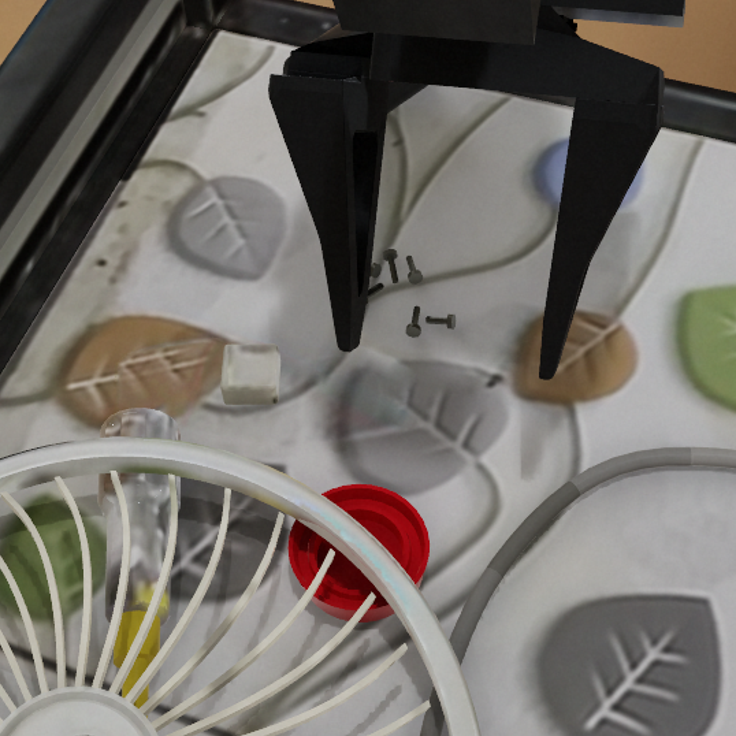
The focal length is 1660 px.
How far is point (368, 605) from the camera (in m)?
0.428
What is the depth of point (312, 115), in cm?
42.0
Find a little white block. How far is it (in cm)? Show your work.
Position in the image: (261, 363)
Endpoints: (250, 343), (250, 404)
Size in the image = 404 - 343 = 61 px
Physical size ≈ 1.9 cm
Depth = focal length × physical size / size in the image = 1660 × 1.9 / 61 = 51.7 cm
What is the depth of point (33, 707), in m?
0.412
